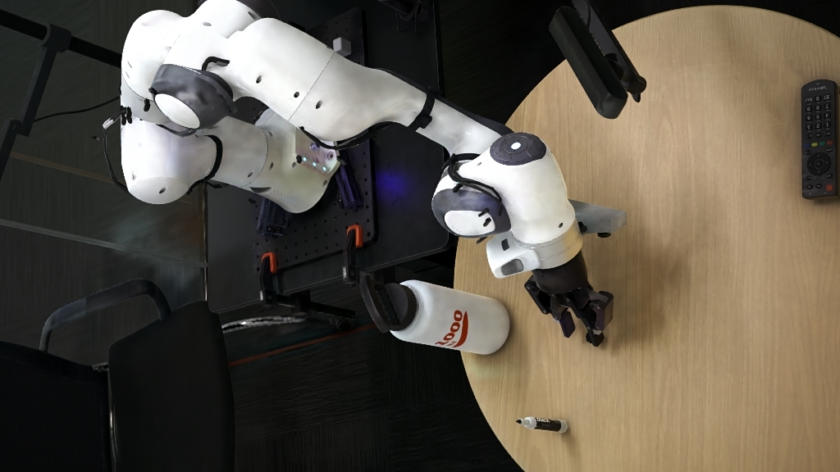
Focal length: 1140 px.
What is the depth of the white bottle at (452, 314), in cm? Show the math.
Actual size: about 8.9 cm
Endpoints: (445, 348), (458, 290)
Size in pixels = sqrt((458 - 445)^2 + (348 - 290)^2) = 59 px
Distance = focal length * actual size / size in pixels = 1140 * 8.9 / 59 = 172.0 cm
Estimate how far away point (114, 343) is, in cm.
288.7
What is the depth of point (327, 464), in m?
2.913
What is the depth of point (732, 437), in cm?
152.4
